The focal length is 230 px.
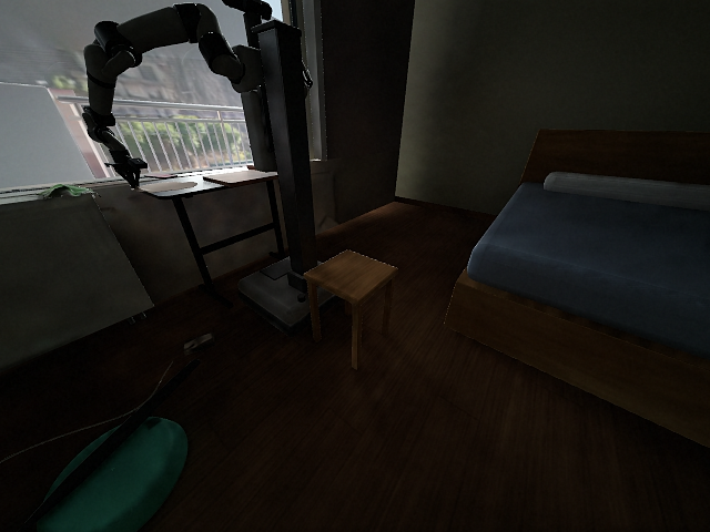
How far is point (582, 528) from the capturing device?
643 millimetres

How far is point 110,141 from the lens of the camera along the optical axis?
2.806 feet

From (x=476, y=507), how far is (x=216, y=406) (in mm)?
936

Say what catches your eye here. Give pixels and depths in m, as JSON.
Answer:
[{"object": "small grey block", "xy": [193, 343], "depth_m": 1.129}, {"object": "green cloth", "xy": [62, 188], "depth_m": 0.904}, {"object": "wooden stool", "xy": [361, 270], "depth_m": 1.001}, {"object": "wooden cutting board", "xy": [241, 181], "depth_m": 1.118}, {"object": "pale dough sheet", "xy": [170, 186], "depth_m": 1.073}, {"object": "long black bar", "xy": [78, 472], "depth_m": 0.648}]

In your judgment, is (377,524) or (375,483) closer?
(377,524)

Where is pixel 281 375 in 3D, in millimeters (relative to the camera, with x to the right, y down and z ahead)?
(-325, 482, 1023)

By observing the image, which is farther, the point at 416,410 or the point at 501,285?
the point at 501,285

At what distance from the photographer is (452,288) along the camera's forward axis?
1.592 m

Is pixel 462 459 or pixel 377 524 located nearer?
pixel 377 524

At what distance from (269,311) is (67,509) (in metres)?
0.786

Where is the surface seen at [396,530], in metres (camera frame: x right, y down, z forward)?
(0.114, 0.724, 0.634)

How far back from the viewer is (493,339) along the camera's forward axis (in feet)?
3.751

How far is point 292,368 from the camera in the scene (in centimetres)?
105.2

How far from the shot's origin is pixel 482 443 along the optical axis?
81.1cm

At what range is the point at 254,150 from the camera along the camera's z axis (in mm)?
967

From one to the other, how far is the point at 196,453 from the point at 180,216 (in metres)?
1.050

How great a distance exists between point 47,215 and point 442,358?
5.699 feet

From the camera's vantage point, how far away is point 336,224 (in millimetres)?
2552
